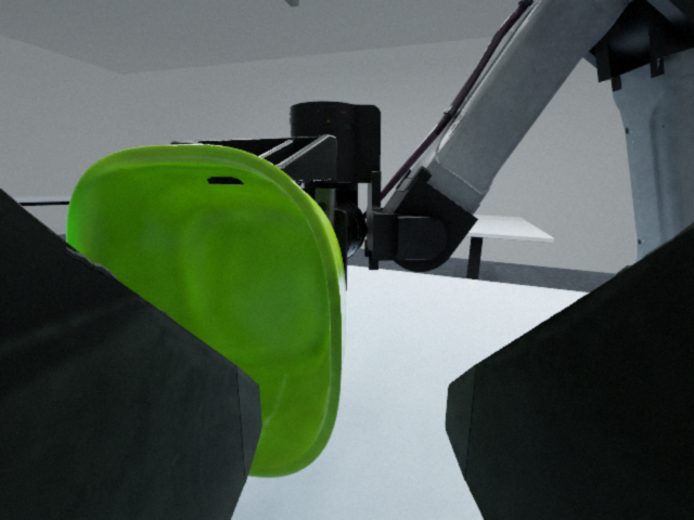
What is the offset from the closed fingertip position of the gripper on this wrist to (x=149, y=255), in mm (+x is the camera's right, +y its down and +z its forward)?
(-76, -28, 53)

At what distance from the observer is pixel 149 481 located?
0.037 m

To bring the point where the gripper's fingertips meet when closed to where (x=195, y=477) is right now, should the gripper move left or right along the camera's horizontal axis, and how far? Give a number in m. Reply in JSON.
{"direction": "left", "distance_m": 0.022}

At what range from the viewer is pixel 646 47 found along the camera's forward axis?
266 mm

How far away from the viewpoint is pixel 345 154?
0.864 feet

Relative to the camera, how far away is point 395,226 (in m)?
0.258

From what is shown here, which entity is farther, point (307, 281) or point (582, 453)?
point (307, 281)

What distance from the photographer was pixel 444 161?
0.856 feet

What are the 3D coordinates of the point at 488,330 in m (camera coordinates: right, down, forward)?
(0.251, 0.126, 0.616)

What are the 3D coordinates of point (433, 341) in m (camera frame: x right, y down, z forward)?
(0.140, 0.133, 0.565)

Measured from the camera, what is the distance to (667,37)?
9.48 inches

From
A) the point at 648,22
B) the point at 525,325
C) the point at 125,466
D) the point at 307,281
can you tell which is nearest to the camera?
the point at 125,466

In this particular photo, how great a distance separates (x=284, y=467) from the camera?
98mm

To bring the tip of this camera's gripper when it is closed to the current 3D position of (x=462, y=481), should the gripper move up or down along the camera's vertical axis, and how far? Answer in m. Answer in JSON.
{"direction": "down", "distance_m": 0.163}

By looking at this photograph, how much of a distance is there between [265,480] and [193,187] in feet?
0.888

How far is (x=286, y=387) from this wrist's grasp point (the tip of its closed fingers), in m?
0.058

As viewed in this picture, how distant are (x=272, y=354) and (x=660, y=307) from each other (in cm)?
12.7

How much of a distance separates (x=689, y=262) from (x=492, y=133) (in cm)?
26.9

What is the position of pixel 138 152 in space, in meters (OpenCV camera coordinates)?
(-0.056, -0.029, 0.093)

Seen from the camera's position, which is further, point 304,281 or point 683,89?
point 683,89

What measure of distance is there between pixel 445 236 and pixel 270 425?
18.3cm

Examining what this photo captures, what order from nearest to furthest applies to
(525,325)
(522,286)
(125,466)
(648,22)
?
(125,466) → (648,22) → (525,325) → (522,286)

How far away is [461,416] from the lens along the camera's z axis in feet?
0.227

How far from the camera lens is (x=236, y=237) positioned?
0.434ft

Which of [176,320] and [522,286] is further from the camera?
[522,286]

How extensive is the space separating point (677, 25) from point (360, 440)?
411 mm

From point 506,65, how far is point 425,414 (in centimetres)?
33.9
